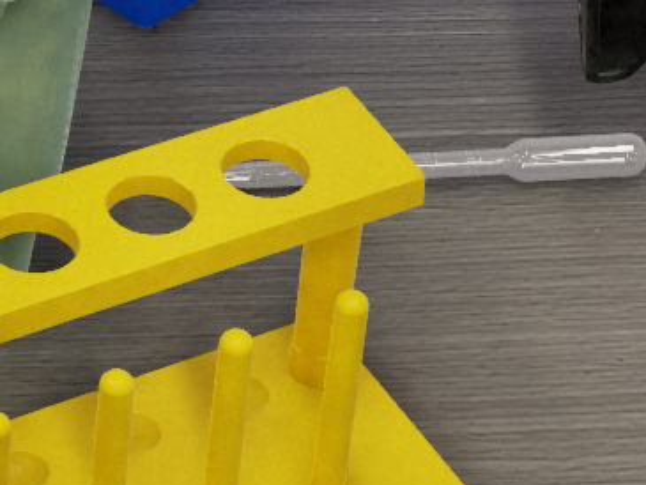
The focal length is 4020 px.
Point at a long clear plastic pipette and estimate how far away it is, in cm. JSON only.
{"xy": [546, 163], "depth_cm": 112.3}
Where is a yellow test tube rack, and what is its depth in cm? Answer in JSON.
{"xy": [280, 446], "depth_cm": 101.8}
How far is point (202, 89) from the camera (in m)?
1.14
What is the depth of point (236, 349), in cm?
94.3
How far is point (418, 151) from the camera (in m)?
1.13
